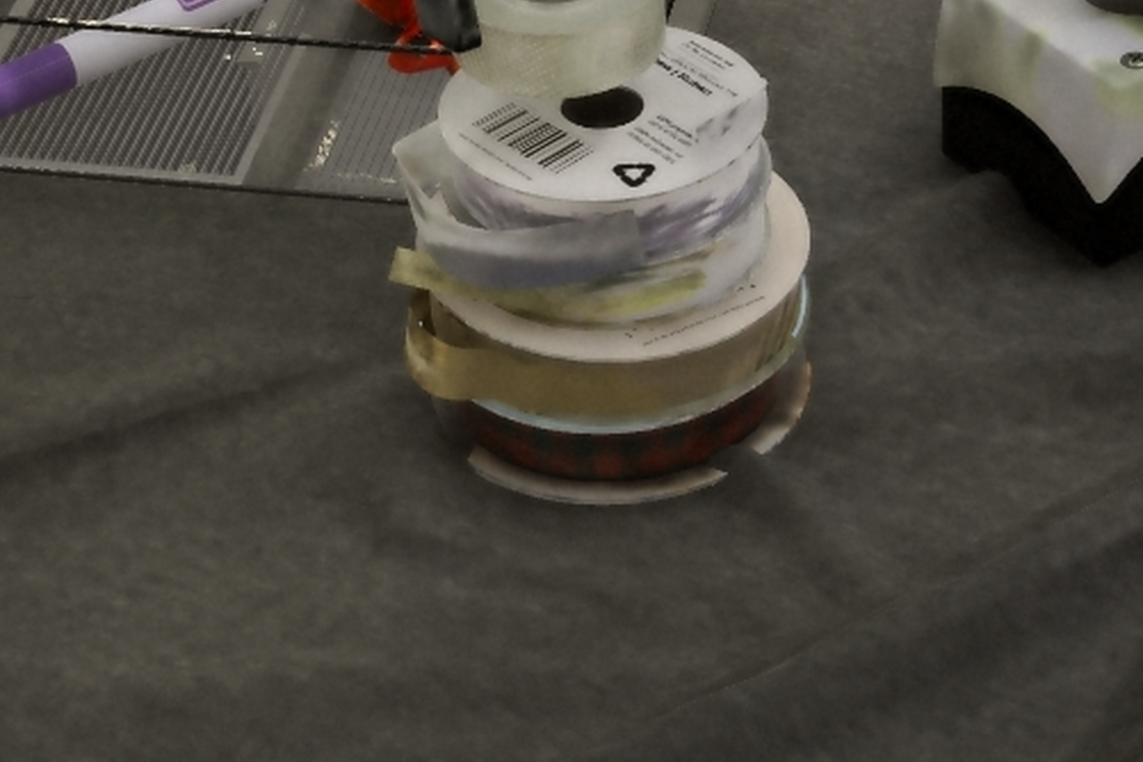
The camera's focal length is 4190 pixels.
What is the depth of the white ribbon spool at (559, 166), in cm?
103.0
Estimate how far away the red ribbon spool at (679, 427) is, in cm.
106.3
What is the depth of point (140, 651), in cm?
101.5
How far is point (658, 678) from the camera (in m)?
0.990
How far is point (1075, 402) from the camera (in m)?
1.065
